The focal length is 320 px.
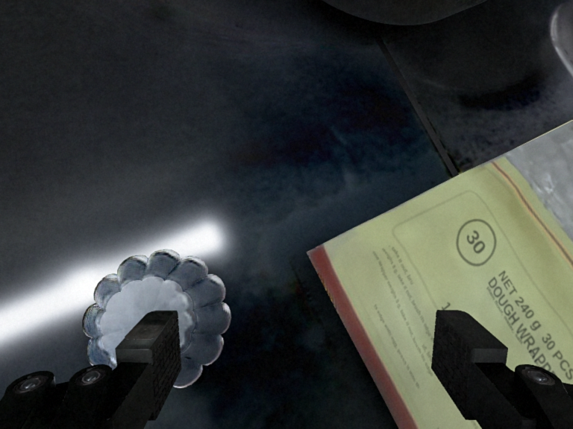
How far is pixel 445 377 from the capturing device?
0.271 feet

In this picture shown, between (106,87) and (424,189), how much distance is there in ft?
0.612

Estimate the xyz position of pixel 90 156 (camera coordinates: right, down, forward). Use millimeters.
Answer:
(-98, -29, 163)

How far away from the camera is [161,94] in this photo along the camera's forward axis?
0.177m

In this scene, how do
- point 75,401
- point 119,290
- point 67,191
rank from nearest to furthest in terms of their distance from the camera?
point 75,401 < point 119,290 < point 67,191

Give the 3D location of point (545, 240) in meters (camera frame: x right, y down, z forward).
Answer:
(0.152, 0.016, 0.190)

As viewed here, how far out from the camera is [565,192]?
0.203 metres

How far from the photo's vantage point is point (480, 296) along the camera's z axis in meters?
0.177

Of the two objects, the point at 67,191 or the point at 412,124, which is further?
the point at 412,124

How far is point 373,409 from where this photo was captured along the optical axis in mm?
156

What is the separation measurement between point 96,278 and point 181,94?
0.105 m

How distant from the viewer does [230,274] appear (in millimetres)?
160

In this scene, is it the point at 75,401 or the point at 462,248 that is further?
the point at 462,248

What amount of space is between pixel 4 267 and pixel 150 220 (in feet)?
0.210

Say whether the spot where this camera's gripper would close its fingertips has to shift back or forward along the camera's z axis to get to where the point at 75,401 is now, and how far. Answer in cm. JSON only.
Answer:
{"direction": "back", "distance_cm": 3.2}

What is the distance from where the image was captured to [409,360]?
161mm

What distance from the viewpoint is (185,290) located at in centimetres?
13.5

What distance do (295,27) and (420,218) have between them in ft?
0.462

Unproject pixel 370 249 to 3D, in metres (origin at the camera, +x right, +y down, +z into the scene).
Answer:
(0.045, 0.019, 0.173)

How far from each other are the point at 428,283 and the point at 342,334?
0.179ft

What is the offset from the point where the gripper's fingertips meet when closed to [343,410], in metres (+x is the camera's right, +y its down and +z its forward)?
(0.022, 0.059, 0.066)

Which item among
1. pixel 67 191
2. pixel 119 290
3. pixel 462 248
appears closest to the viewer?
pixel 119 290

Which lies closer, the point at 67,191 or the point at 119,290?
the point at 119,290

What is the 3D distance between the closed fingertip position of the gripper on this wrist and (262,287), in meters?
0.076

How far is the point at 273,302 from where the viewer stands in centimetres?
16.1

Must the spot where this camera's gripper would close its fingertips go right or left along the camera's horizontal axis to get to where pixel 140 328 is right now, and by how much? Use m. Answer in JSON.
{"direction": "left", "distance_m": 0.041}

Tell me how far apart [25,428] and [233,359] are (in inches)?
4.20
